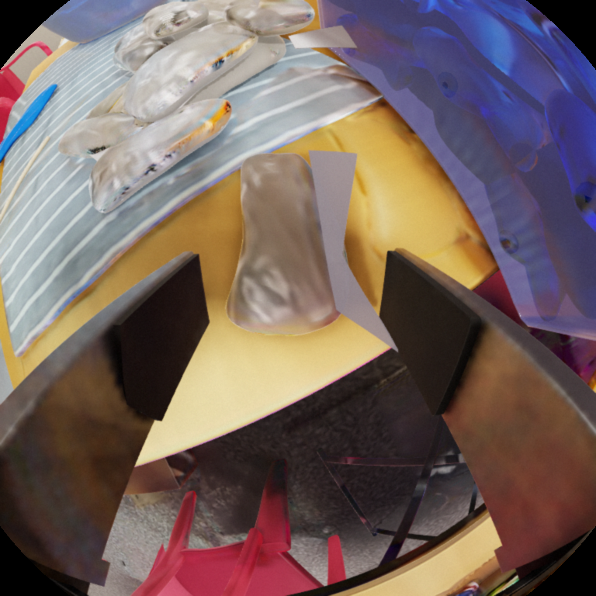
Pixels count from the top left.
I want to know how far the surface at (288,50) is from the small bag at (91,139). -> Approx. 0.143 m.
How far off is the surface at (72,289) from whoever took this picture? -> Approx. 0.104 m.
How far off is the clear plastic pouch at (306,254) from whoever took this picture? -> Approx. 0.102 m.
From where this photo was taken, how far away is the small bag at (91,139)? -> Approx. 0.093 m.
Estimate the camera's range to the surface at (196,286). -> Approx. 0.085 m.
